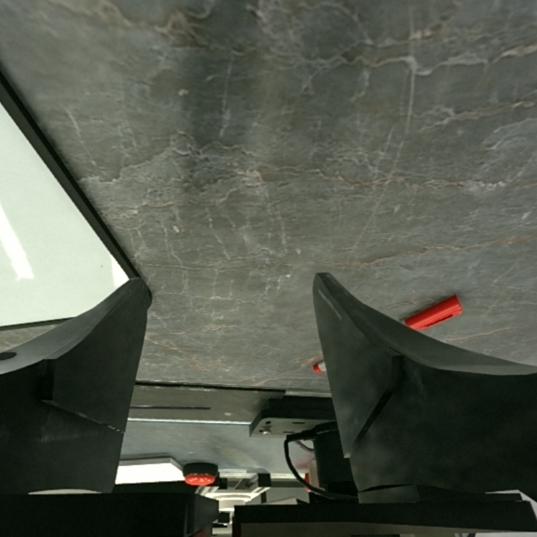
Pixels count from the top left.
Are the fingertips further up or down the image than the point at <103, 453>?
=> up
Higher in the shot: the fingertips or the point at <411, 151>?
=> the point at <411, 151>
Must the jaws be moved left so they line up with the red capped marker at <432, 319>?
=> no
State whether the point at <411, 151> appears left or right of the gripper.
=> right
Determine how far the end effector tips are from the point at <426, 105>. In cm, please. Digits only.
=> 10.6
